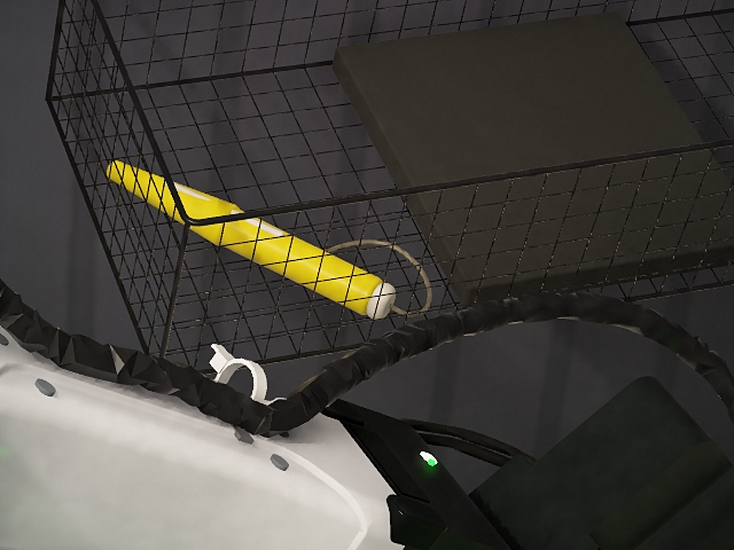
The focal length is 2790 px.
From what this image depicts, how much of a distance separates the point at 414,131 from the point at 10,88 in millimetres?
155

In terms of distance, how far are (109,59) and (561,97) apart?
0.17 metres

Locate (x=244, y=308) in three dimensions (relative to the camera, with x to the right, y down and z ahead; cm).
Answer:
(-5.1, 1.4, 116.6)

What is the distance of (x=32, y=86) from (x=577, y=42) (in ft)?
0.70

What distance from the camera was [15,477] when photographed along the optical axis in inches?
28.47

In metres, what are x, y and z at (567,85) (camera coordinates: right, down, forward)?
(0.077, -0.073, 1.074)

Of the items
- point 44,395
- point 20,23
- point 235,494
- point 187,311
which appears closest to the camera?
point 44,395

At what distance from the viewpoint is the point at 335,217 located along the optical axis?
3.790ft

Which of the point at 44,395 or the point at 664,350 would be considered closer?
the point at 44,395

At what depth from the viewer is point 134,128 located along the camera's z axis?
3.577 ft

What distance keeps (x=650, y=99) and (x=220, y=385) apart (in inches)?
14.04

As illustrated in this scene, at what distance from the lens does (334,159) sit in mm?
1137

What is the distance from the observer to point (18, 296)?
2.344 ft

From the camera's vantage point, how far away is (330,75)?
111.1 cm

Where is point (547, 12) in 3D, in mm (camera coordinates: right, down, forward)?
(74, -107, 1134)

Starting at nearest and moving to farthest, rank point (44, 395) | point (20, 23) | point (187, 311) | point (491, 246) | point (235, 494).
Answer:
point (44, 395)
point (235, 494)
point (491, 246)
point (20, 23)
point (187, 311)

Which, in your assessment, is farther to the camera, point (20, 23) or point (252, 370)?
point (20, 23)

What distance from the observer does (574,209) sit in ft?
3.35

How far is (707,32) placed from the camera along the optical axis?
117.3cm

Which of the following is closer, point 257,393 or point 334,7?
point 257,393

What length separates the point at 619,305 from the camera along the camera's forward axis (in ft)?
3.08
